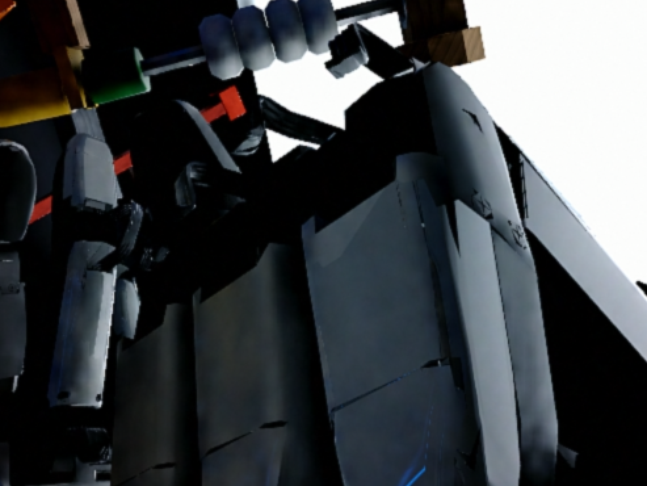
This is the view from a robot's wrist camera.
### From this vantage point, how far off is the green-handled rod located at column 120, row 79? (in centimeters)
~28.9 centimeters

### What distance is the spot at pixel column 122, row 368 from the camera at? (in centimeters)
~8.8 centimeters

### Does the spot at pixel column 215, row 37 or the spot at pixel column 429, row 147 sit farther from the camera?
the spot at pixel column 215, row 37

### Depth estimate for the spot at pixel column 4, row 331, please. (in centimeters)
~27.6 centimeters

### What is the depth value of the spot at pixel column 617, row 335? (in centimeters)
~7.6 centimeters

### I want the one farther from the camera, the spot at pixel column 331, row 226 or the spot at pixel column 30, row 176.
the spot at pixel column 30, row 176

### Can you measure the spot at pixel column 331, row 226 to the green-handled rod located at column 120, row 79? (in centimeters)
~25.1 centimeters

